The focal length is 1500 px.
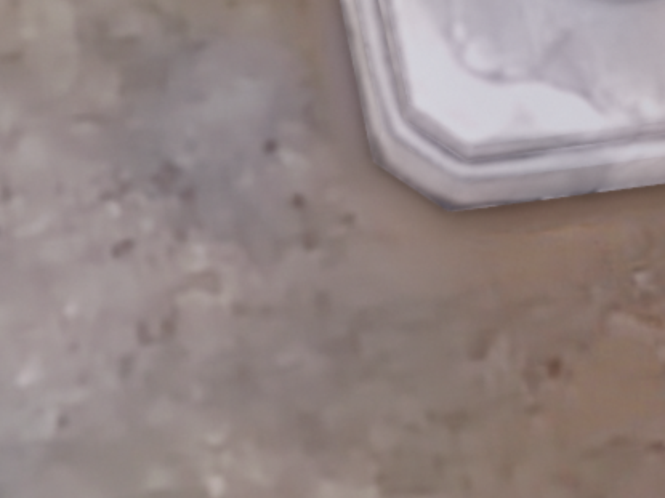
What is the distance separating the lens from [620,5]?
92.7cm

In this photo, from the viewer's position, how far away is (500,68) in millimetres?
904

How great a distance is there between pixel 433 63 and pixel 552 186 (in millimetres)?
107

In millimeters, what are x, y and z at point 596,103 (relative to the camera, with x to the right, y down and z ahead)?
(153, -85, 902)

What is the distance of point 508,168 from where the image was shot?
2.964 ft

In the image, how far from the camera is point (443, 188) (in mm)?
918

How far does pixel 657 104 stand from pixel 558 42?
6.8cm

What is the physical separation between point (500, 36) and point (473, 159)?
0.076 m

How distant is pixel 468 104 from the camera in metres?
0.893

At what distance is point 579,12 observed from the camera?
3.027 feet

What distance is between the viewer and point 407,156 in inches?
35.91

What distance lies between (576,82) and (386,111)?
4.38 inches

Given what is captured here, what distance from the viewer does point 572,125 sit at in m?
0.895

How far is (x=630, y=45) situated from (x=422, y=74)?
12.6 cm

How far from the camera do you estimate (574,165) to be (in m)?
0.908

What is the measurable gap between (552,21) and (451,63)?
0.068 m

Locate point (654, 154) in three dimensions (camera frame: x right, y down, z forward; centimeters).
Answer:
(18.9, -5.6, 91.6)

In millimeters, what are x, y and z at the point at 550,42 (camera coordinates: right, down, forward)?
(128, -123, 913)
